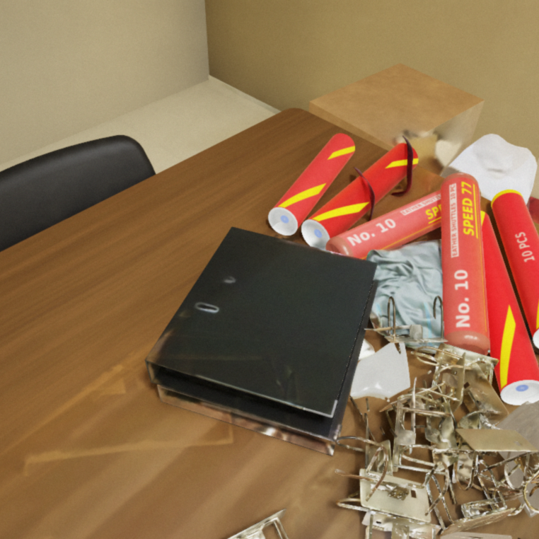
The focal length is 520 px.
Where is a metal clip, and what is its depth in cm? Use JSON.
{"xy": [479, 445], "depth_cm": 69.8}
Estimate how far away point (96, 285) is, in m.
1.013
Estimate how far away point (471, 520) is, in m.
0.678
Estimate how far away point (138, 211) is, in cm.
117.4
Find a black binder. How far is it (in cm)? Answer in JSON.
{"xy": [269, 354], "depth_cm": 78.5}
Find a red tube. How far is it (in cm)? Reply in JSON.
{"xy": [513, 231], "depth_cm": 106.0}
